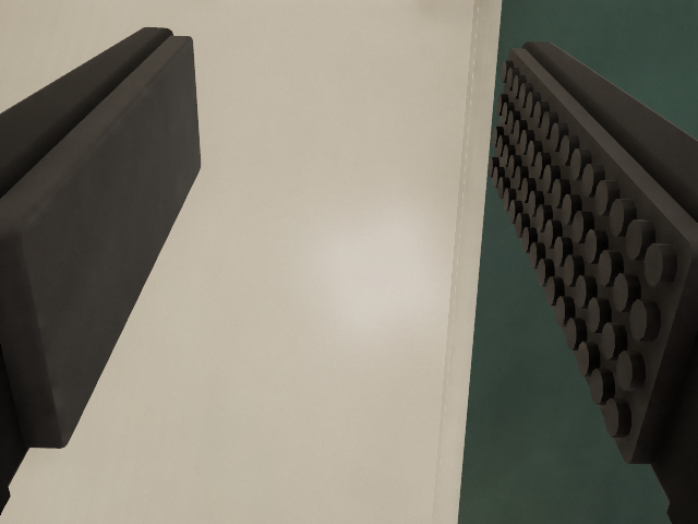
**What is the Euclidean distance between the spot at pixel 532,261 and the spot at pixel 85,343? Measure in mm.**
50 mm

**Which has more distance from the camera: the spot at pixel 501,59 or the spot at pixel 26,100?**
the spot at pixel 501,59

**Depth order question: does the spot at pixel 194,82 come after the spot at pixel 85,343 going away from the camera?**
yes

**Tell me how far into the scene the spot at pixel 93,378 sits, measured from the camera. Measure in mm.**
64 mm

